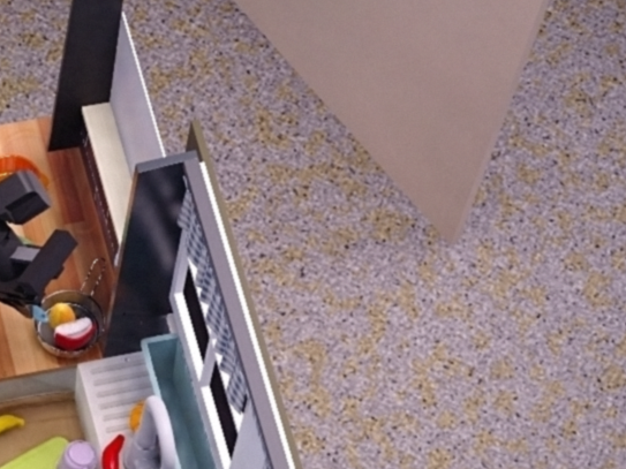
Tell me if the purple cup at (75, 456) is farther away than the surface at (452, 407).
no
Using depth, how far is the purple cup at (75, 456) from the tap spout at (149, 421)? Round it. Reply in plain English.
Roughly 0.2 m in a straight line.
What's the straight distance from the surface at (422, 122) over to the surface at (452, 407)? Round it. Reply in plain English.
Approximately 0.5 m.
